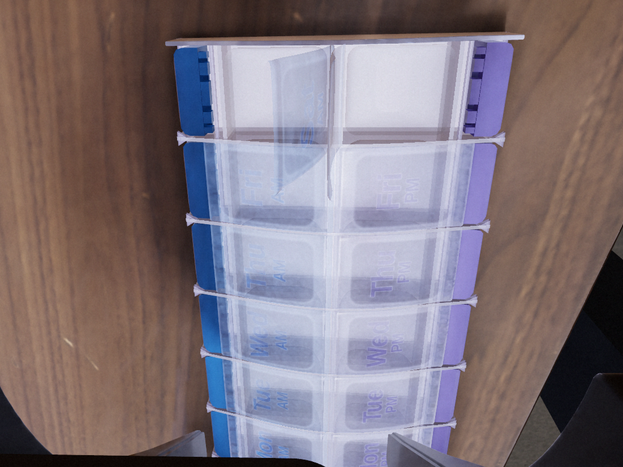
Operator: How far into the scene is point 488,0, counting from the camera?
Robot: 151 mm
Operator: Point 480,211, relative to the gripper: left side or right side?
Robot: Right
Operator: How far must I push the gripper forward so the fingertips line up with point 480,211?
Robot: 43 mm
